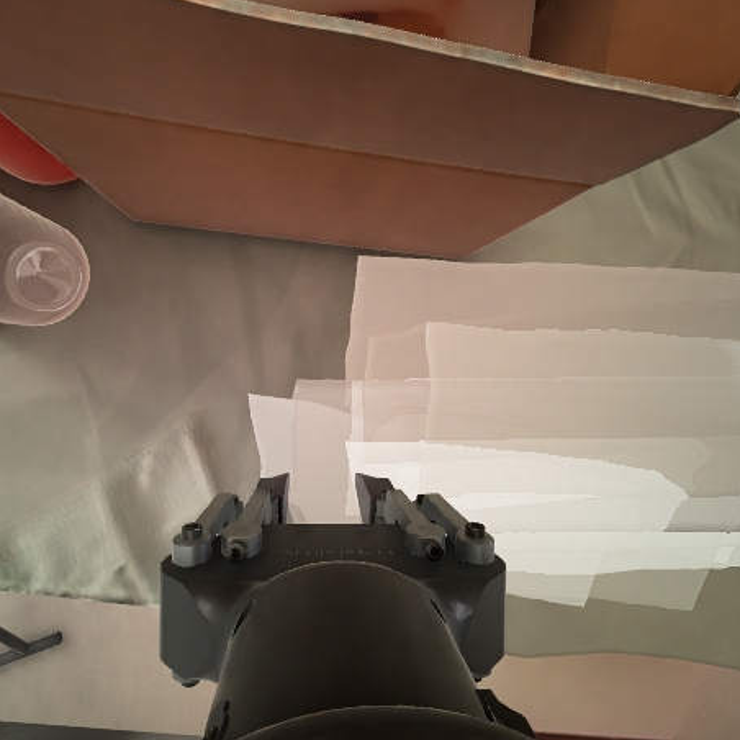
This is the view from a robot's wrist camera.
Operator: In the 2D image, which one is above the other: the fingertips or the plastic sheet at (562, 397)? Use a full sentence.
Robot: The plastic sheet at (562, 397) appears above the fingertips in the 2D image.
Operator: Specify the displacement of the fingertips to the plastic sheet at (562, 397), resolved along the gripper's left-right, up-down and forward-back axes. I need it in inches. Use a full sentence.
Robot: I can touch the plastic sheet with my fingertips by moving 5.9in right, 1.6in up and 1.1in forward.
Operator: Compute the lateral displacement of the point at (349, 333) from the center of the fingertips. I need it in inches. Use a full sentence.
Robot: Centering the tool tip on the point at (349, 333) calls for a sideways translation of 0.8in right.
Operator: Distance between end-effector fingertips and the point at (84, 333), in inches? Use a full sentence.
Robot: The point at (84, 333) sits 7.0in from the gripper's fingertips.
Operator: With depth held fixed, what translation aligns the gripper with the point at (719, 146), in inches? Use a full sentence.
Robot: Centering the claw on the point at (719, 146) means moving it 10.9in right and 8.3in up.
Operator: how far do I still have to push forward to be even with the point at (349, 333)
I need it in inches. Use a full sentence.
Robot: Along the gripper's pointing direction, the point at (349, 333) lies ahead of the fingertips by 2.0in.
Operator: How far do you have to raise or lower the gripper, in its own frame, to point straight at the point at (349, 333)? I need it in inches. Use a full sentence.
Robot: The up/down move of the end effector in its own frame that lines it up with the point at (349, 333) is 3.2in up.
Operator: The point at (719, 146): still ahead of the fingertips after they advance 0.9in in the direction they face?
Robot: Yes.
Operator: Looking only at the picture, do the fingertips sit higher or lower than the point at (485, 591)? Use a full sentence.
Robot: In the picture, the fingertips appear higher than the point at (485, 591).
